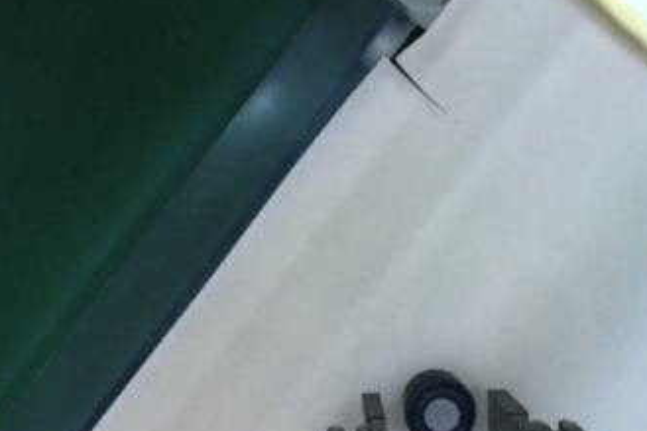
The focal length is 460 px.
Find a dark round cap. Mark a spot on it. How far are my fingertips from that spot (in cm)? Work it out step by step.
Where the fingertips would meet: at (436, 416), depth: about 18.4 cm
Dark round cap: at (435, 406), depth: about 18.4 cm
Ahead = object depth - fingertip depth = 18.4 - 18.4 = 0.0 cm
Right of the fingertips: about 0.0 cm
Down from the fingertips: about -0.4 cm
Distance = sqrt(ahead^2 + right^2 + down^2) = sqrt(0.0^2 + 0.0^2 + (-0.4)^2) = 0.4 cm
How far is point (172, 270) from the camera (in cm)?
19.5
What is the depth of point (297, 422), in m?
0.198
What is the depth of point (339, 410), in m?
0.197
